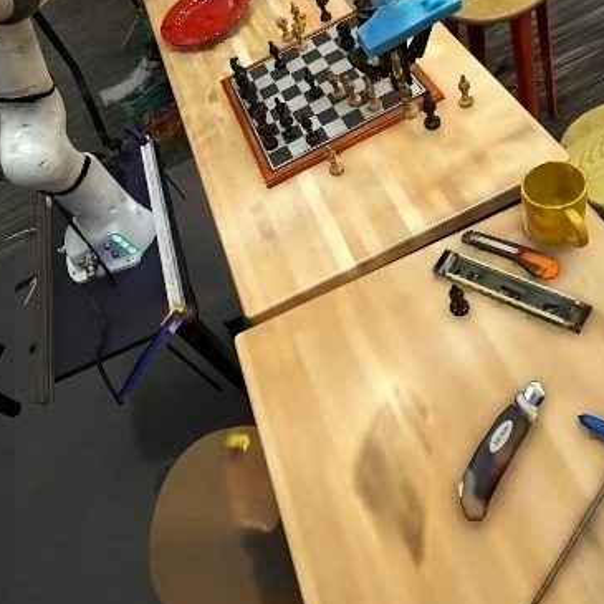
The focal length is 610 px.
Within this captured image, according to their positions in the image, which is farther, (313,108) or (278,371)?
(313,108)

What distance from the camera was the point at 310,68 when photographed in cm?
125.4

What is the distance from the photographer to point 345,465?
2.806 ft

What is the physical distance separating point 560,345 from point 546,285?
0.09 m

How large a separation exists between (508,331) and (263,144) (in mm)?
590

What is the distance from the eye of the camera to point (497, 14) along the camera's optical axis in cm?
162.7

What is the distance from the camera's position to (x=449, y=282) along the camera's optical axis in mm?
932

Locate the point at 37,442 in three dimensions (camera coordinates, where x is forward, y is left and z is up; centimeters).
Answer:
(228.7, 97.1, -50.4)

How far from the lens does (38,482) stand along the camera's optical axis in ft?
7.23

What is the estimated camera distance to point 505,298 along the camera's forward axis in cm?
87.4

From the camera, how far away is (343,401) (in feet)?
2.95

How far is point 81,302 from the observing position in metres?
1.29

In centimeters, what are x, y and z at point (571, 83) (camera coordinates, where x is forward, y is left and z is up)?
(227.6, -104.5, 85.0)

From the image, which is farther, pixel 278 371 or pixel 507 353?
pixel 278 371

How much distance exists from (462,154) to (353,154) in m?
0.20

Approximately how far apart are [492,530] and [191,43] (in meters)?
1.24

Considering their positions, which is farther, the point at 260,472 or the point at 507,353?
the point at 260,472
